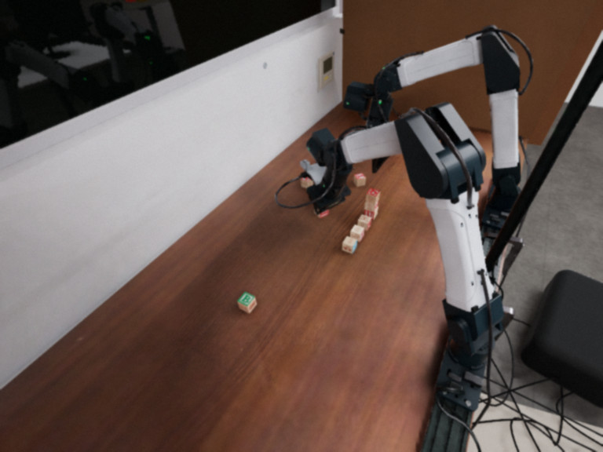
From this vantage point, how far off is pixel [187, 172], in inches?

The camera is 34.7 inches from pixel [187, 172].

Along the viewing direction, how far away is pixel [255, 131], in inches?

Depth: 42.6 inches.

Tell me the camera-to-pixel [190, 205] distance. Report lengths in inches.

It's roughly 36.7 inches from the lens.

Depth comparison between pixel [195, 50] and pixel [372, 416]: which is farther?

Pixel [195, 50] is deeper.

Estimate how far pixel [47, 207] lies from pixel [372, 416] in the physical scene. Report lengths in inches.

Roughly 28.1 inches in a straight line.

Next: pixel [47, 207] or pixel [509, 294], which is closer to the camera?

Pixel [47, 207], it seems.

